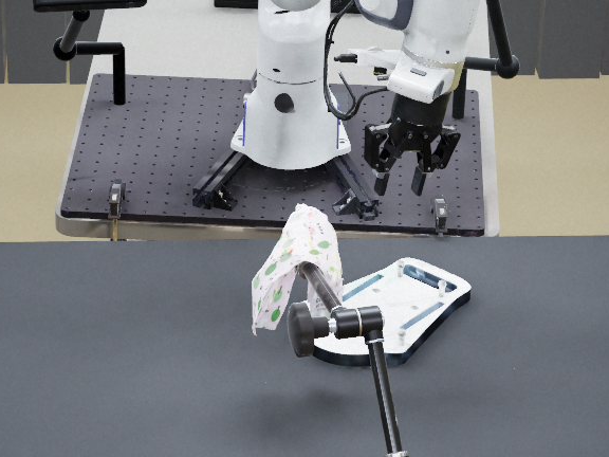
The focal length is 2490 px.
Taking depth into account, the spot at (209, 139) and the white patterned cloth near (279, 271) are 0.78 m apart.
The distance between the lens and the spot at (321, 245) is 3.30 m.
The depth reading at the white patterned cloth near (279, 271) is 3.29 m.
